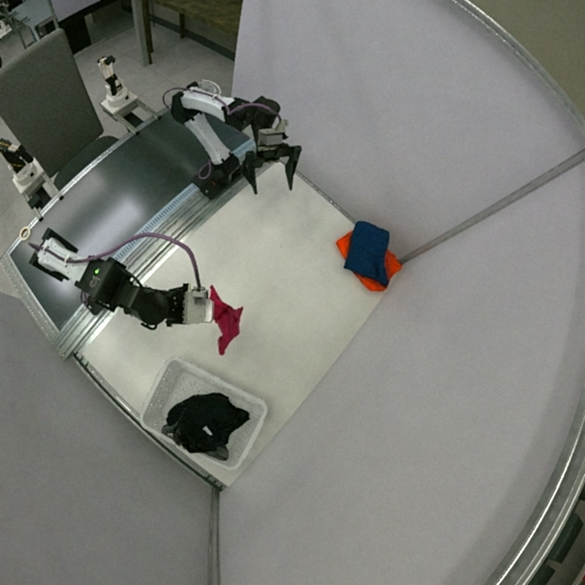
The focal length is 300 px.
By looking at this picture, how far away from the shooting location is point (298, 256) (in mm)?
1118

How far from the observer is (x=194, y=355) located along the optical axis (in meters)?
0.960

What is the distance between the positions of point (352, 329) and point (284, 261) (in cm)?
36.1

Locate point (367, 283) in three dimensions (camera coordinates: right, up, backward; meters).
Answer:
(0.295, 0.034, -1.137)

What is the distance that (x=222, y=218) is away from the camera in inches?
42.60

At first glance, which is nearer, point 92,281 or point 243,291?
point 92,281

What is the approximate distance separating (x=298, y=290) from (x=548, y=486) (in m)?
0.978

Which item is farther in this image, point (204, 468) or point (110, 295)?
point (204, 468)

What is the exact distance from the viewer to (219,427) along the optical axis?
83.7cm

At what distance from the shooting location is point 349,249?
1.130 m

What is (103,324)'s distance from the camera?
91.4 centimetres

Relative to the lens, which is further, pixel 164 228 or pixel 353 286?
pixel 353 286

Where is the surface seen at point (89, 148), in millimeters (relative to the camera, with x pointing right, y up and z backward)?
(-1169, 828, -1285)

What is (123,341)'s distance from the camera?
91.1 cm

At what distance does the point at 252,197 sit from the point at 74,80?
3.724ft

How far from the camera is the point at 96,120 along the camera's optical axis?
120.8cm

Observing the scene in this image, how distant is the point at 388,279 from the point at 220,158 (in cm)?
79.2
